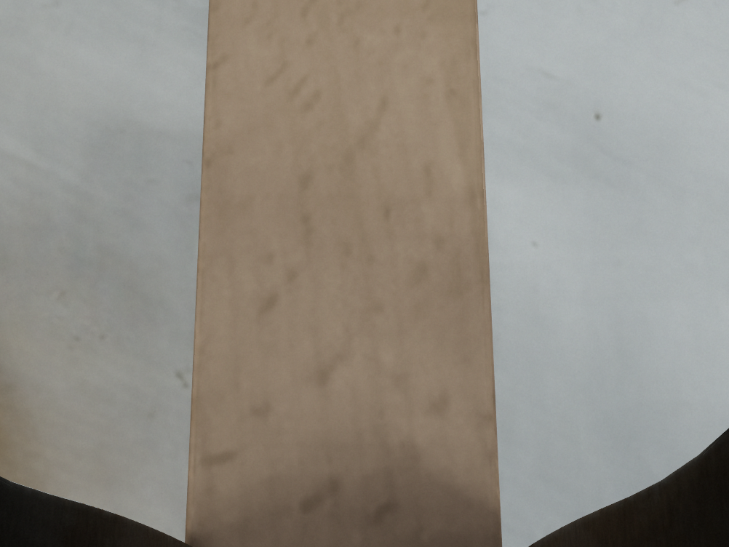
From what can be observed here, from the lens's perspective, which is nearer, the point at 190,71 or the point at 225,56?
the point at 225,56

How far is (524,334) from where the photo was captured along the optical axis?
0.21 metres

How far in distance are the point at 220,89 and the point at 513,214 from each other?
11.2 cm

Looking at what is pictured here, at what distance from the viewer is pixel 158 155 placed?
8.23 inches

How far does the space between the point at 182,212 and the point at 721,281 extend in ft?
0.38

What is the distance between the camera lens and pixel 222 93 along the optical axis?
108 mm

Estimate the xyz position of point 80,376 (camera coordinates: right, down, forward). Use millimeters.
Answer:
(-59, 21, 205)

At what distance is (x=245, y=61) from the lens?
0.357ft

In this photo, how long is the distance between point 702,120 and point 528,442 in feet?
0.26

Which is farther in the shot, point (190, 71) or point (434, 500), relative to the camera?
point (190, 71)

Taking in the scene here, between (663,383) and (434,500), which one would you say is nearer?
(434,500)

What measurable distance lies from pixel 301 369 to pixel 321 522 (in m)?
0.01

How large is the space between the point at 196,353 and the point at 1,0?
143mm

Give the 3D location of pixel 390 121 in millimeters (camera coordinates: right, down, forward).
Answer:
(3, -16, 105)

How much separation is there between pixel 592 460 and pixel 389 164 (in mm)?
122

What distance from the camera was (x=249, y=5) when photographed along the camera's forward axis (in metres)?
0.11

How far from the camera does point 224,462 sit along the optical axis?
0.10m

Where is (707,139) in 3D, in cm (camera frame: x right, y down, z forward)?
(7.3, -2.9, 21.2)

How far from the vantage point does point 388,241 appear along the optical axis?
10.1 cm

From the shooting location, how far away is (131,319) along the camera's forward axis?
0.21m

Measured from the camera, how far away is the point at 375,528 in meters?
0.09
